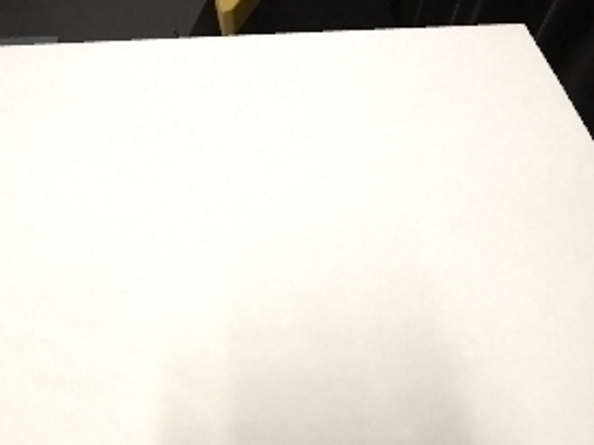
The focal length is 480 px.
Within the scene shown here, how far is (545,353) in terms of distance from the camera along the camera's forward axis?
23.2 centimetres

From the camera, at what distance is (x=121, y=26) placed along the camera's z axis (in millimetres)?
1734

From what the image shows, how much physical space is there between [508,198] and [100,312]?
235 millimetres

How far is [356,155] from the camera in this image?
0.311m

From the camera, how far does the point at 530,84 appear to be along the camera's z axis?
0.366 meters

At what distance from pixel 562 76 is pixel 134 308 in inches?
26.11

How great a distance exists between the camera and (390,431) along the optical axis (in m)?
0.200

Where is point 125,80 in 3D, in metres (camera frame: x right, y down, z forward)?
(-0.116, -0.085, 0.343)

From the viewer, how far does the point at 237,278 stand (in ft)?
0.811

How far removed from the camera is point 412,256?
0.264 m

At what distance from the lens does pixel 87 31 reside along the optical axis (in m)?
1.708

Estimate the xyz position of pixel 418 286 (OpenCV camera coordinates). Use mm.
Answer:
(61, 39, 252)

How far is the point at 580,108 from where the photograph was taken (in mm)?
693

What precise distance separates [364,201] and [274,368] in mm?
116

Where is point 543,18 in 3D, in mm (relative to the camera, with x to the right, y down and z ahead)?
(344, -264, 796)
